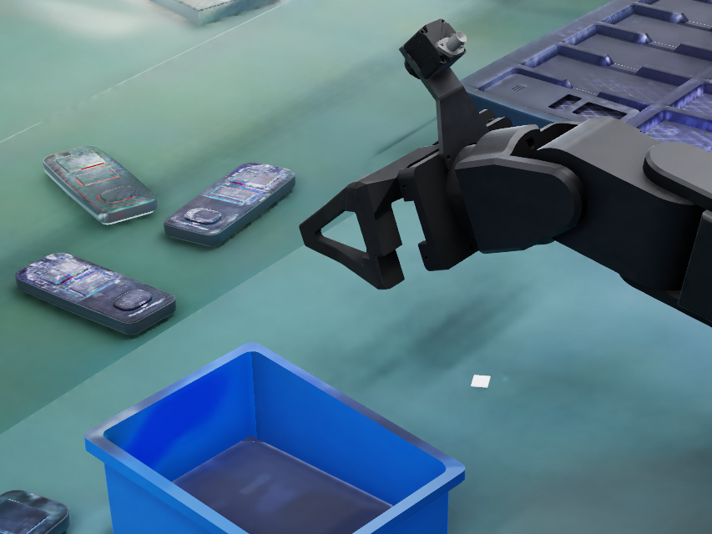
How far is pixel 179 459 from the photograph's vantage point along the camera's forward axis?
115.9 centimetres

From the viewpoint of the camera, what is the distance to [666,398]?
4.108 ft

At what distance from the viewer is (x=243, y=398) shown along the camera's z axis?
1.18m

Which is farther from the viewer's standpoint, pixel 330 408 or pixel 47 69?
pixel 47 69

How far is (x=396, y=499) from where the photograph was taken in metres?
1.14

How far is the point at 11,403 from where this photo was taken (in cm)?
129.2

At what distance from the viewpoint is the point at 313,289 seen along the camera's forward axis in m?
1.39

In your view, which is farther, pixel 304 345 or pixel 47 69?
pixel 47 69

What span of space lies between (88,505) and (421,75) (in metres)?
0.32

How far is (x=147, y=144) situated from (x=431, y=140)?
0.22 m

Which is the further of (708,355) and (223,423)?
(708,355)

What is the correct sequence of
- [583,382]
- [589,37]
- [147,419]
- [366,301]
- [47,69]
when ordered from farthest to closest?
[47,69] > [589,37] > [366,301] > [583,382] > [147,419]

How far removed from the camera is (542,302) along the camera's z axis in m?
1.36

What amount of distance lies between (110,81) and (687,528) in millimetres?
790

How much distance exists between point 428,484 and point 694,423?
0.21 meters

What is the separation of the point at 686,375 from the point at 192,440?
31.2 centimetres

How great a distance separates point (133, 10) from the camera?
6.241 feet

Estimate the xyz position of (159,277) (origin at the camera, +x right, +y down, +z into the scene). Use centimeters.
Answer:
(-13.3, 0.7, 142.9)

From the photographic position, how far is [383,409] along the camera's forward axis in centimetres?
125.2

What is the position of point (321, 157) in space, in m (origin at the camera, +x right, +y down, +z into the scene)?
(-0.026, -0.083, 1.589)

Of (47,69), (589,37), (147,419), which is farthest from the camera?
(47,69)

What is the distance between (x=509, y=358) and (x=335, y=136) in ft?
1.23

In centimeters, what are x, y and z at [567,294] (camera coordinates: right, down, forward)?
(13.7, 1.8, 136.8)
